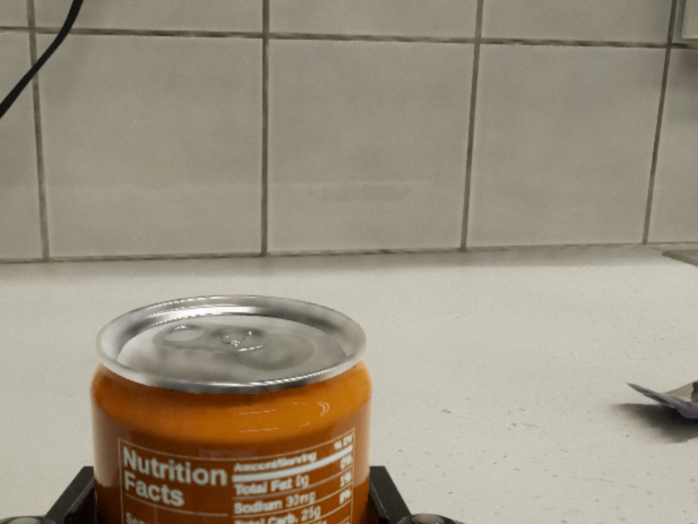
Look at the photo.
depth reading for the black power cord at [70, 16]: 57.2 centimetres
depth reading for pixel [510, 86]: 75.5 centimetres
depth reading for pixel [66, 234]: 67.1 centimetres
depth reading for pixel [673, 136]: 81.5 centimetres
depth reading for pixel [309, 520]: 13.6 centimetres
